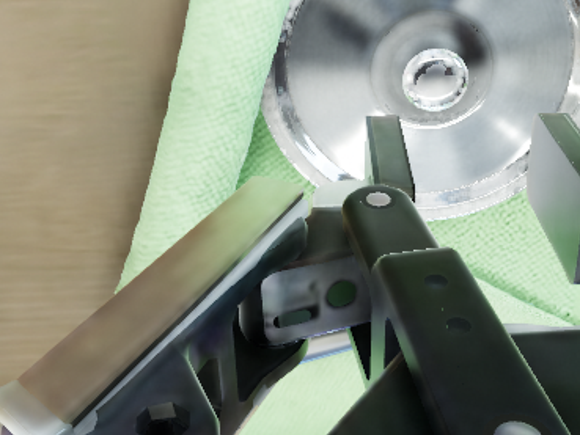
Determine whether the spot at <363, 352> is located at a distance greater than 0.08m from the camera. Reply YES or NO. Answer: YES
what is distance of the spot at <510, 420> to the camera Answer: The depth is 0.077m.
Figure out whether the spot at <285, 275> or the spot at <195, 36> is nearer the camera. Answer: The spot at <285, 275> is nearer the lens.
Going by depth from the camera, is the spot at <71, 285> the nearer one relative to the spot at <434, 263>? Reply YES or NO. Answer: NO
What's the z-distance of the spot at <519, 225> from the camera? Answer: About 0.233m.
